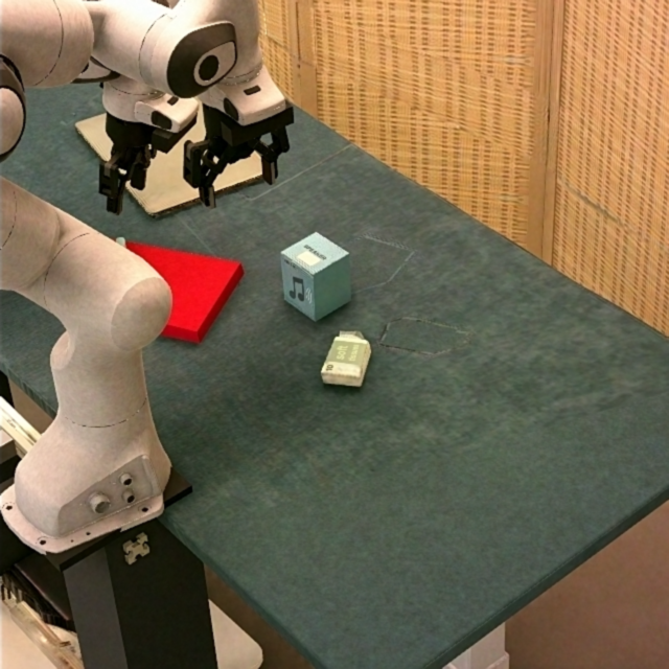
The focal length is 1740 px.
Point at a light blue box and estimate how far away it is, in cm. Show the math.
Pixel: (303, 283)
Edges: (312, 234), (320, 318)
Size in the image = √((320 − 312)² + (318 − 234)²) = 84 px
True size ≈ 12.2 cm
Depth = focal length × true size / size in the image = 1740 × 12.2 / 84 = 252.7 cm
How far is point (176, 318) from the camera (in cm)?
246.6
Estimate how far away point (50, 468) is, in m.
2.149
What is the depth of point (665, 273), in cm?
318.7
